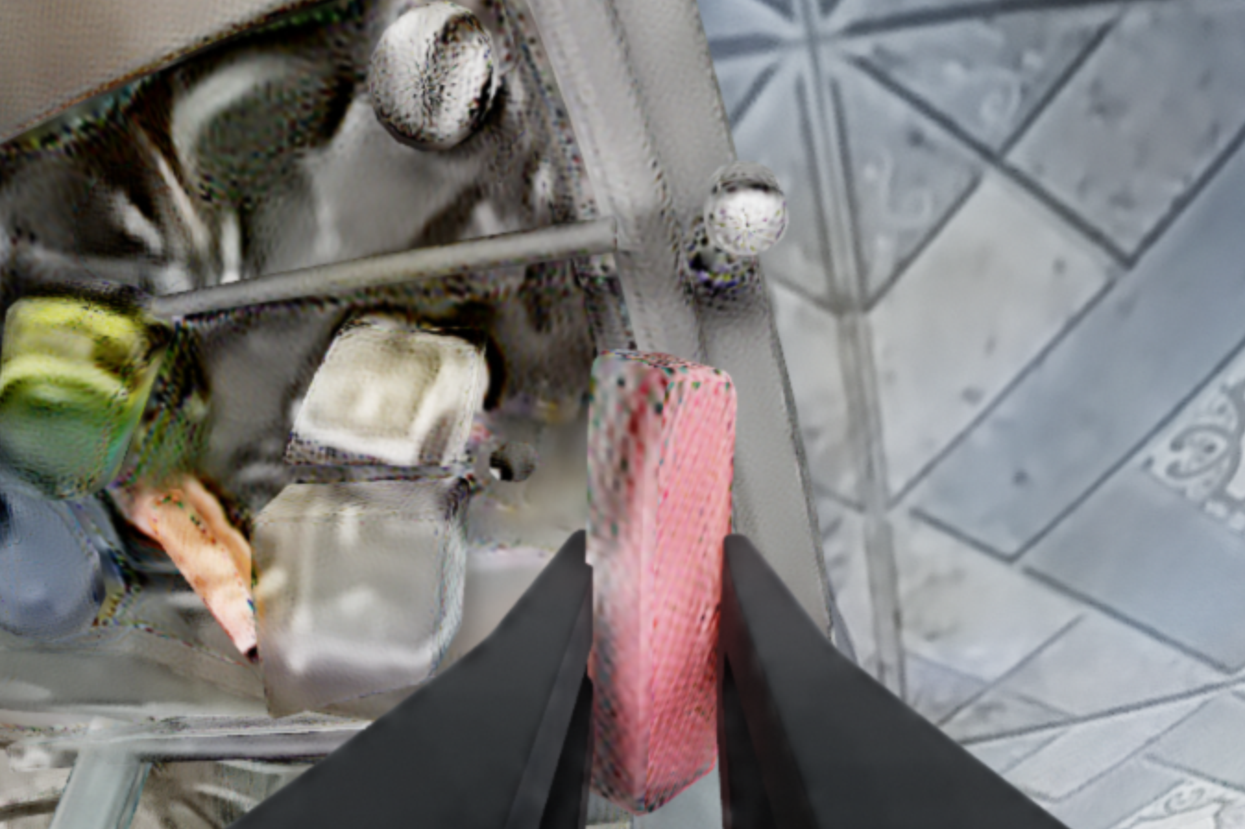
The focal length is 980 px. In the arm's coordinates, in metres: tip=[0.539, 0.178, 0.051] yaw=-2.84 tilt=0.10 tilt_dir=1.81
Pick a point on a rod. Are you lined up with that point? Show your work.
Rod: at (425, 266)
Spot straight below the gripper: (666, 297)
Offset right in the image ≈ -0.042 m
Offset up in the image ≈ 0.006 m
Image right, in the arm's axes = (cos(yaw), sin(yaw)) = (cos(-2.84), sin(-2.84)) = (-0.955, -0.297)
Image up, in the arm's axes = (-sin(yaw), cos(yaw)) = (0.297, -0.955)
Move = offset right × image right + offset up × image up = -0.042 × (-0.955, -0.297) + 0.006 × (0.297, -0.955) = (0.042, 0.007) m
Goal = tip + move = (0.539, 0.178) + (0.042, 0.007) = (0.581, 0.185) m
Distance to move = √(0.042² + 0.007²) = 0.043 m
Lined up (within 0.02 m)? 0.043 ≥ 0.02, so no
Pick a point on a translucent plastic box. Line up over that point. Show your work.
Translucent plastic box: at (392, 584)
Spot straight below the gripper: (666, 297)
Offset right in the image ≈ -0.060 m
Offset up in the image ≈ -0.076 m
Image right, in the arm's axes = (cos(yaw), sin(yaw)) = (cos(-2.84), sin(-2.84)) = (-0.955, -0.297)
Image up, in the arm's axes = (-sin(yaw), cos(yaw)) = (0.297, -0.955)
Move = offset right × image right + offset up × image up = -0.060 × (-0.955, -0.297) + (-0.076) × (0.297, -0.955) = (0.035, 0.090) m
Goal = tip + move = (0.539, 0.178) + (0.035, 0.090) = (0.574, 0.268) m
Distance to move = √(0.035² + 0.090²) = 0.097 m
Lined up before moving (within 0.02 m)? 0.097 ≥ 0.02, so no
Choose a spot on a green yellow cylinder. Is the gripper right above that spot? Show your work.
Green yellow cylinder: at (78, 325)
Spot straight below the gripper: (666, 297)
Offset right in the image ≈ -0.127 m
Offset up in the image ≈ -0.014 m
Image right, in the arm's axes = (cos(yaw), sin(yaw)) = (cos(-2.84), sin(-2.84)) = (-0.955, -0.297)
Image up, in the arm's axes = (-sin(yaw), cos(yaw)) = (0.297, -0.955)
Move = offset right × image right + offset up × image up = -0.127 × (-0.955, -0.297) + (-0.014) × (0.297, -0.955) = (0.117, 0.051) m
Goal = tip + move = (0.539, 0.178) + (0.117, 0.051) = (0.656, 0.229) m
Distance to move = √(0.117² + 0.051²) = 0.128 m
Lined up (within 0.02 m)? 0.128 ≥ 0.02, so no
